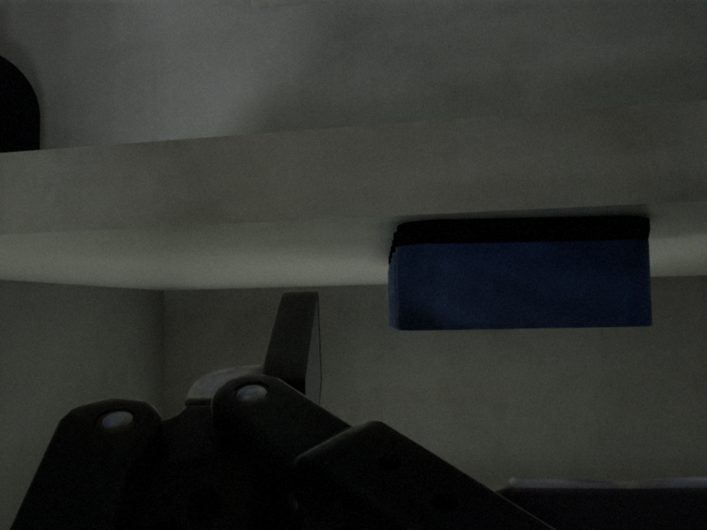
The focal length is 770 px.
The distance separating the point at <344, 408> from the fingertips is 295 mm.
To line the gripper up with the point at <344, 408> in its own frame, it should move 44 mm to the left and 176 mm down.
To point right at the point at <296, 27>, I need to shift 75 mm to the left and 29 mm up.
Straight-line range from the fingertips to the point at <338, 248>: 60 mm.
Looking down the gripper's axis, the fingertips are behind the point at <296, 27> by 345 mm.
